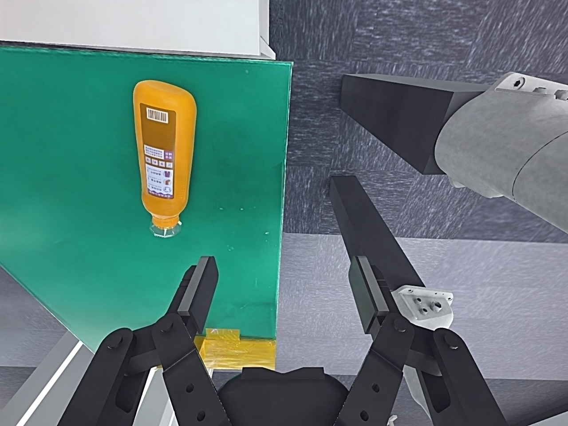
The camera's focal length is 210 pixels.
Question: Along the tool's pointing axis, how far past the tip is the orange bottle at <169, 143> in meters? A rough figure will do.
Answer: Around 0.24m.

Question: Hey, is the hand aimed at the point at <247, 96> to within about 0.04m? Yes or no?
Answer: No.

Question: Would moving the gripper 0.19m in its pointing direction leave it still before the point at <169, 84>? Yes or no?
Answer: Yes.

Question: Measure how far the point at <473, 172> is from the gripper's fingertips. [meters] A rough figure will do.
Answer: Around 0.36m.

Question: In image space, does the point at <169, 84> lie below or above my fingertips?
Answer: Above.

